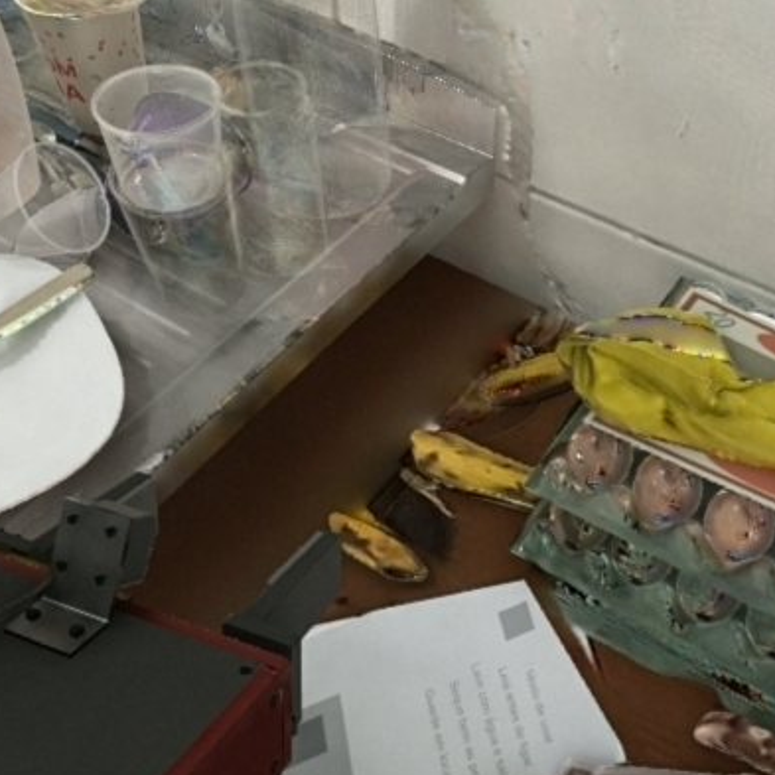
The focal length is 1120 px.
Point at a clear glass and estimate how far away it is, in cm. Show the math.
Location: (196, 251)
Edge pixels: (138, 244), (238, 232)
Size in pixels = sqrt((238 - 138)**2 + (244 - 232)**2) = 101 px
Physical size ~ 6.1 cm
Depth = focal length * physical size / size in pixels = 1120 * 6.1 / 101 = 67.6 cm
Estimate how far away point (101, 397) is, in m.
0.65
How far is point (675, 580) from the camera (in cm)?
70.7
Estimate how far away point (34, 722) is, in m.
0.33
